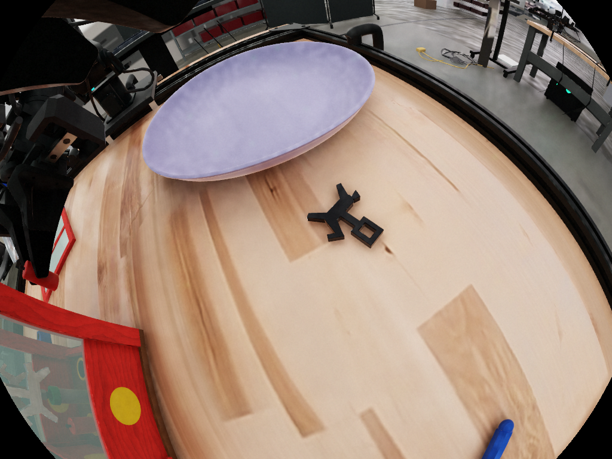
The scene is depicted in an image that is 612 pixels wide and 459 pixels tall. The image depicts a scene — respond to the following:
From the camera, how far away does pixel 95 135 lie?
106 mm

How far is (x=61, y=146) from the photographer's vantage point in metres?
0.09

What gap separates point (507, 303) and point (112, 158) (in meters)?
0.50

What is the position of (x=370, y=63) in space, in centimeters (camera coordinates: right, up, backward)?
(8.7, 22.3, -25.1)

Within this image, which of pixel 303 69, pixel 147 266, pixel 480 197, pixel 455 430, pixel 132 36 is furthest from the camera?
pixel 132 36

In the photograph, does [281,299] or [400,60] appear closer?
[281,299]

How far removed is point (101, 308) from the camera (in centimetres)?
15.4

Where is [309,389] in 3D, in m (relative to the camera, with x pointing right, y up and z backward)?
(0.002, -0.089, -0.109)

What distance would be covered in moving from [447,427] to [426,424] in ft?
0.05

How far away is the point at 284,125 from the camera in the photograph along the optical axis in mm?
202

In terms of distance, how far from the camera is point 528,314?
3.86 inches

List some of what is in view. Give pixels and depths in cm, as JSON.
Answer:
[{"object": "lavender plate", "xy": [271, 97], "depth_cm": 23.3}, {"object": "candle", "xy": [51, 281], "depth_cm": 9.6}]

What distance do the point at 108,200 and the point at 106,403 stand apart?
24.6 cm

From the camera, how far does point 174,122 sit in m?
0.24

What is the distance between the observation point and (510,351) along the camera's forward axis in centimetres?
9.2

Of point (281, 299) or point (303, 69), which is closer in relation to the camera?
point (281, 299)

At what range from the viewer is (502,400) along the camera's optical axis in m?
0.08

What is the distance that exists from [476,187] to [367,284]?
0.12 m
